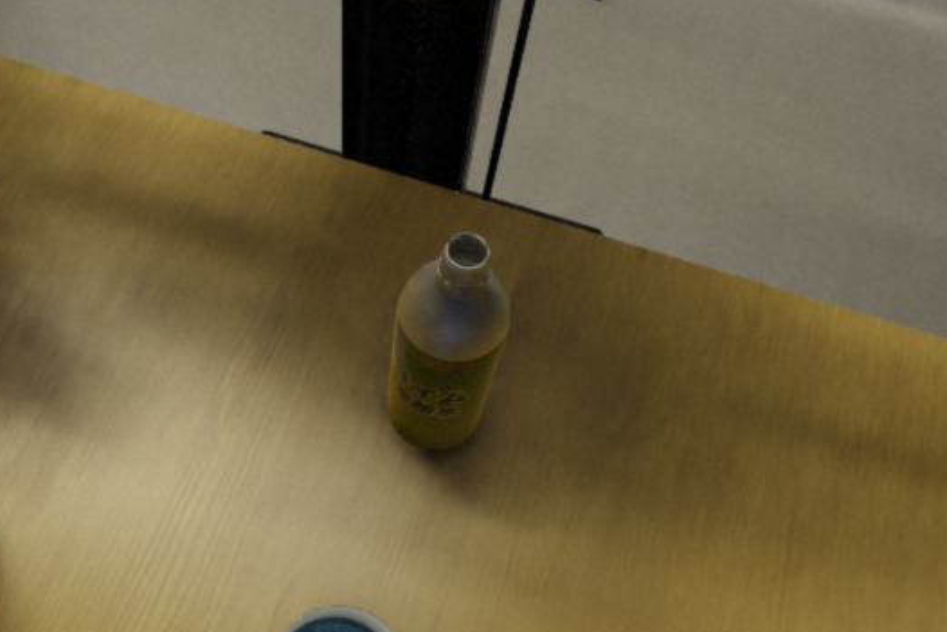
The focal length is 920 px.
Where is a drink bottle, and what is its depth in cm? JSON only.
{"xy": [438, 402], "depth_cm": 56.8}
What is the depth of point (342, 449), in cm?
64.1
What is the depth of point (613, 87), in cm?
179.0
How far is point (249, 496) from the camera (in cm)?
62.4
